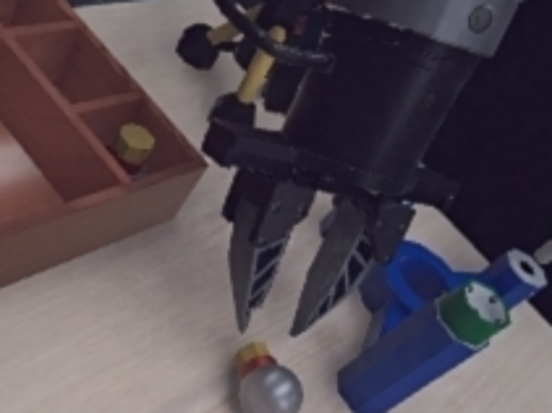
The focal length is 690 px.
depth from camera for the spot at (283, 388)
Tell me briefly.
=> I'd say 0.354 m.
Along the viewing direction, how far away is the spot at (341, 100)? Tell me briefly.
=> The camera is 0.321 m from the spot at (341, 100).
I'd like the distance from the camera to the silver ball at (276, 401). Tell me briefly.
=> Its depth is about 0.351 m.
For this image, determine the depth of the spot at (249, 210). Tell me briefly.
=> It's about 0.342 m away.
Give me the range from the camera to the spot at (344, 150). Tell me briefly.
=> Somewhere near 0.323 m.
